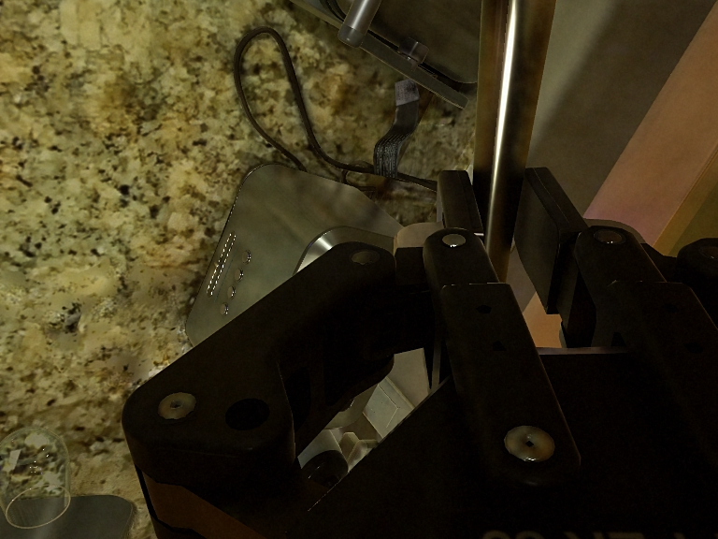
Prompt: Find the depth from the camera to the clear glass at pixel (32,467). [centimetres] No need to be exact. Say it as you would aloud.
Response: Seventy centimetres.

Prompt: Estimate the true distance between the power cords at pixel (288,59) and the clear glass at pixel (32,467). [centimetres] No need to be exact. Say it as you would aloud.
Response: Fifty-four centimetres.

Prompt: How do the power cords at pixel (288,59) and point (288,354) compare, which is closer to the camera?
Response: Point (288,354).

